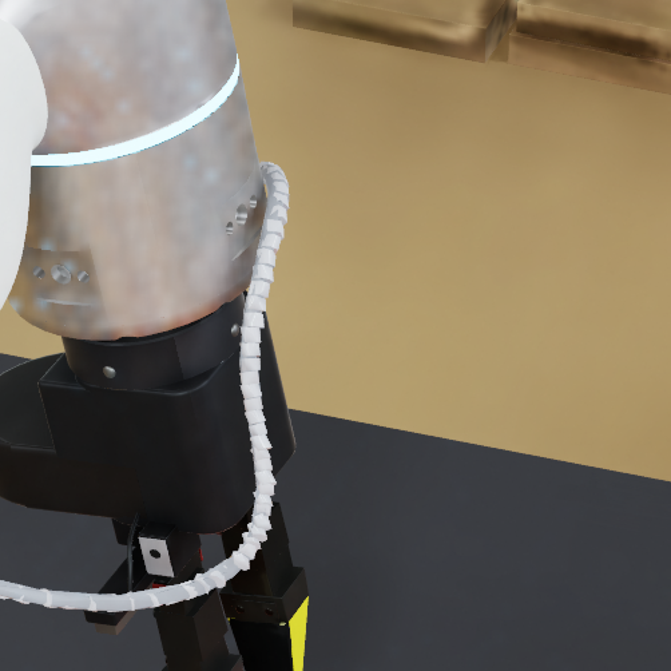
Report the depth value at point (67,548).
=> 1.94 m
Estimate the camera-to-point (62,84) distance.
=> 1.44 m
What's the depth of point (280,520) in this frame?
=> 1.63 m
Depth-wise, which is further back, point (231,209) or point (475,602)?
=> Point (475,602)
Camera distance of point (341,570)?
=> 1.93 m
